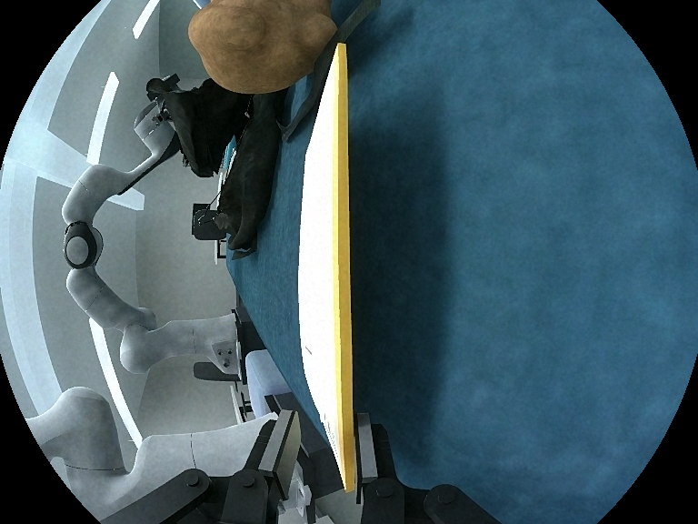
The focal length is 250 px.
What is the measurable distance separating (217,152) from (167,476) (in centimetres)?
60.3

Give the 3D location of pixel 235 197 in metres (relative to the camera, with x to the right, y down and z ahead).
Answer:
(-0.156, -0.088, 0.311)

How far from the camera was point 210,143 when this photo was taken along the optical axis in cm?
39.8

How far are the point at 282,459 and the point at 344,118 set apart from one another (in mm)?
124

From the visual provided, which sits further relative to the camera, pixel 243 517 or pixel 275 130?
pixel 275 130

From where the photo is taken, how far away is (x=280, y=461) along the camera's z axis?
65 mm

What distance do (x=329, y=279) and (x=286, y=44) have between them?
180 millimetres

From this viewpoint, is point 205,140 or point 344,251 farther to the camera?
point 205,140

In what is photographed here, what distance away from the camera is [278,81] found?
17.4cm

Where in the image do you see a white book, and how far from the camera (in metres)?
(327, 295), 0.102 metres

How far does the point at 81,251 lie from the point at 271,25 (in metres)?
0.64

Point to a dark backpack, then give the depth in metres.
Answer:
(258, 146), 0.289 metres

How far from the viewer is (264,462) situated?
0.205 ft

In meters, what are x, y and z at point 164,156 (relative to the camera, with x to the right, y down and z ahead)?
(-0.535, -0.303, 0.534)

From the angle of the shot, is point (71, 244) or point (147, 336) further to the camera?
point (147, 336)

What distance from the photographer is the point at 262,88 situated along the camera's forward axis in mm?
180

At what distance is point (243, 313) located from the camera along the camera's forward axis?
739 millimetres

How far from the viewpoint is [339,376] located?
0.08 metres

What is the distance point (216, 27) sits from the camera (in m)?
0.10
